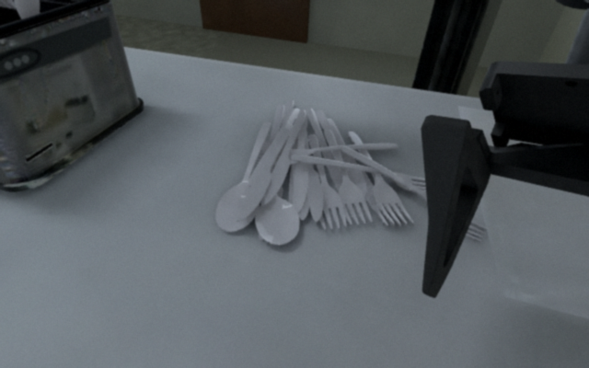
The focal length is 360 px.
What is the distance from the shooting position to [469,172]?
16.5 centimetres

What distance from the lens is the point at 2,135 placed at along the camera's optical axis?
294 mm

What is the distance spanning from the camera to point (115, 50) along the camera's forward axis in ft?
1.26

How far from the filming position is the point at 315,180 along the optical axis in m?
0.34

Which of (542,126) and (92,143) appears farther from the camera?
(92,143)

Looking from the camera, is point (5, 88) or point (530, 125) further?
point (5, 88)

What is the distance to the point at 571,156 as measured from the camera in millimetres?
164

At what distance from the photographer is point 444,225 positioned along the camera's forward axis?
6.01 inches

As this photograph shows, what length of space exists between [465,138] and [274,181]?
0.20m

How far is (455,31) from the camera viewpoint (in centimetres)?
71.5

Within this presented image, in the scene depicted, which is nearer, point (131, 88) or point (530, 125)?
point (530, 125)

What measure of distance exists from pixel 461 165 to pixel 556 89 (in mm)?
45

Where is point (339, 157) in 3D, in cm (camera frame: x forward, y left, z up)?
(36.6, -4.6, 2.7)

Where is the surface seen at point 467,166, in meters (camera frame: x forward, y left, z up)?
(0.159, -0.077, 0.008)

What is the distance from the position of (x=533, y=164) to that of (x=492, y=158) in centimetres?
1.8

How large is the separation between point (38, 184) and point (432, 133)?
0.34 metres

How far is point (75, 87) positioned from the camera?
0.35m
